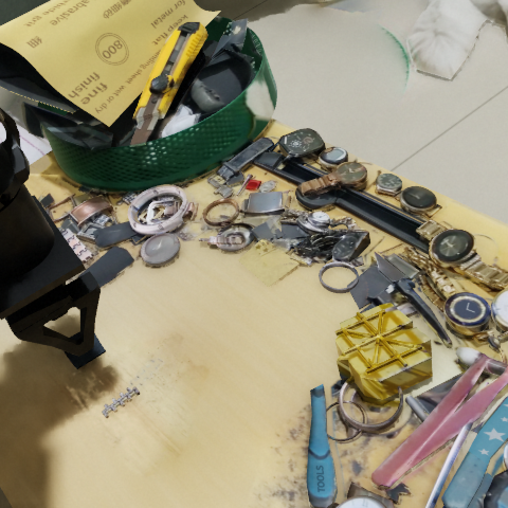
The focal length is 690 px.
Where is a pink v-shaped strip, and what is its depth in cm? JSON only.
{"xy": [428, 441], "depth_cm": 46.3}
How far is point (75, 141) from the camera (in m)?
0.710
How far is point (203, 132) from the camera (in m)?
0.701
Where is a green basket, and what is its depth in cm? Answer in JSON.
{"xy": [167, 152], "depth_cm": 69.8}
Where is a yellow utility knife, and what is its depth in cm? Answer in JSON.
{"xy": [156, 102], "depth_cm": 71.1}
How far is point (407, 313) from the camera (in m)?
0.541
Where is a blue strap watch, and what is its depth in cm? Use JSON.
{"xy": [502, 428], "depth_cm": 46.1}
